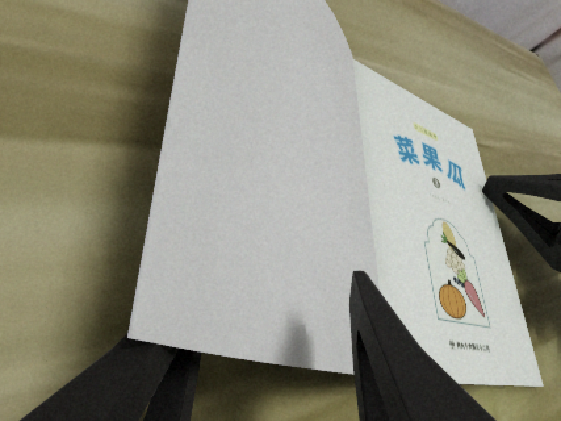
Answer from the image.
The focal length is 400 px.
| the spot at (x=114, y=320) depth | 5.2 inches |
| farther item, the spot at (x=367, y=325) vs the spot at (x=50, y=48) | the spot at (x=50, y=48) |
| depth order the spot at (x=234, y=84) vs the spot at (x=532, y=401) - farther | the spot at (x=532, y=401) |
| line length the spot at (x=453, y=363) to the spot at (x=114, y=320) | 6.7 inches |
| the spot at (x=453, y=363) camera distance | 8.1 inches |
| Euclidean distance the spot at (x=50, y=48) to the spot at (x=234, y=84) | 3.3 inches |
